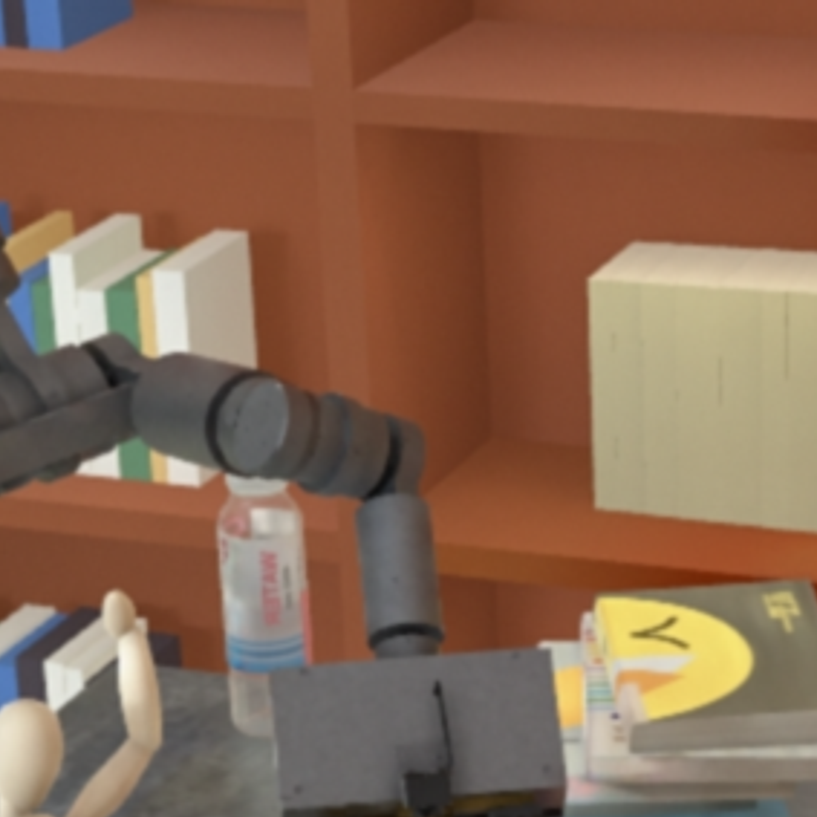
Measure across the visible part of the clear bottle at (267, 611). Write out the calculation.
Physical span ≈ 5.6 cm
Edges: (225, 615), (308, 609)
Apparent span = √((308 - 225)² + (615 - 609)²) = 83 px
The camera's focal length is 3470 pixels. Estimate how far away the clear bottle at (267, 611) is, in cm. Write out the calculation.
Depth = focal length · physical span / apparent span = 3470 · 5.6 / 83 = 234.1 cm
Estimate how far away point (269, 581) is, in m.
2.316
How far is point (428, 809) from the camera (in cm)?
180.2
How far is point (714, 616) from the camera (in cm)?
225.6
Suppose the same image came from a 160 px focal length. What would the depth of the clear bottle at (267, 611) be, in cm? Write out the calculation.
Depth = focal length · physical span / apparent span = 160 · 5.6 / 83 = 10.8 cm
